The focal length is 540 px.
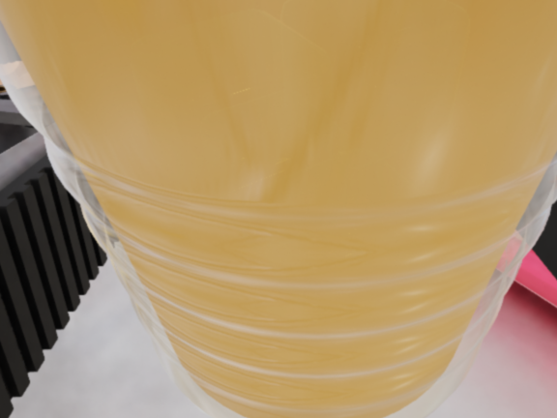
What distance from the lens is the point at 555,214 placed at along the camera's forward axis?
7.7 cm

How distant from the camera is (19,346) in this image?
6.4cm

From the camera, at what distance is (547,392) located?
21.2 cm

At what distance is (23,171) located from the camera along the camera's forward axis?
0.234ft

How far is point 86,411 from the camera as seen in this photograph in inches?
8.01

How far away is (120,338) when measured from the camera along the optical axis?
0.754 feet

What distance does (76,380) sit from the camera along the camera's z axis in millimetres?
214

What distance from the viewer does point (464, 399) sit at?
20.9 cm

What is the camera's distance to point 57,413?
203 mm
